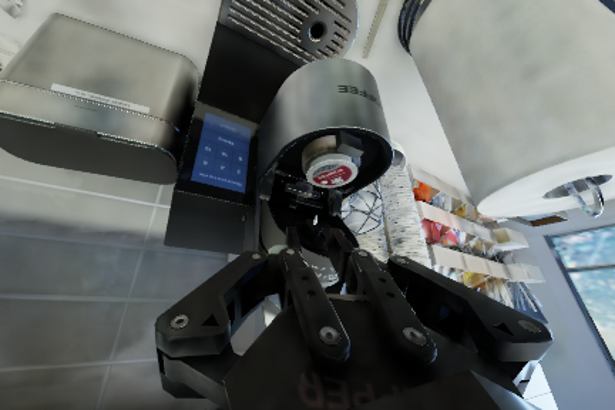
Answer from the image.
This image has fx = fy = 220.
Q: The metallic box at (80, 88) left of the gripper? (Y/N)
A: Y
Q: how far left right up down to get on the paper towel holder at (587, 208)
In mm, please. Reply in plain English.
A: You point straight at the paper towel holder at (587, 208) after moving 244 millimetres right and 15 millimetres up.
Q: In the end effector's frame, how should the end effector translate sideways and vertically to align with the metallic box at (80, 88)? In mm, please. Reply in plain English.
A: In the gripper frame, pointing the fingers straight at the metallic box at (80, 88) calls for a shift of 303 millimetres left and 141 millimetres up.
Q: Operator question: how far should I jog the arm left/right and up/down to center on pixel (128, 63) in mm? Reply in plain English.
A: The sideways and vertical offset from the gripper's axis to pixel (128, 63) is 263 millimetres left and 191 millimetres up.
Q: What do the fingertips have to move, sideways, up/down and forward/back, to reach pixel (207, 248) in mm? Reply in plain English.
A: The end effector reaches pixel (207, 248) with its fingertips after moving 148 millimetres left, 118 millimetres down and 218 millimetres forward.
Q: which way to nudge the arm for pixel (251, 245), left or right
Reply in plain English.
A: To grasp pixel (251, 245), the jaws have to slide left.
